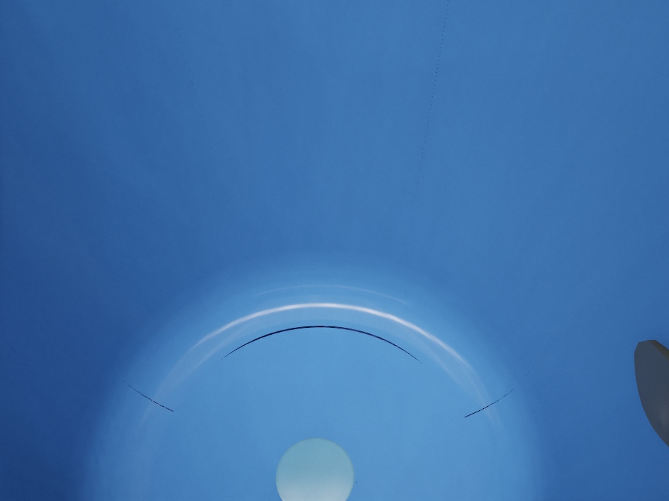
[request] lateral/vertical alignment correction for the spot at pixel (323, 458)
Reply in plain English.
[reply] Shift 1 mm right and 12 mm down.
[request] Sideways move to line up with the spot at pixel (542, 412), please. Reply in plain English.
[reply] Best guess: 27 mm right.
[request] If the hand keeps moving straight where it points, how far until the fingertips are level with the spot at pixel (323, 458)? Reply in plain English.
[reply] 10 mm.
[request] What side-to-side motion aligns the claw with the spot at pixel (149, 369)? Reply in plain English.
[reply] Best guess: 21 mm left.
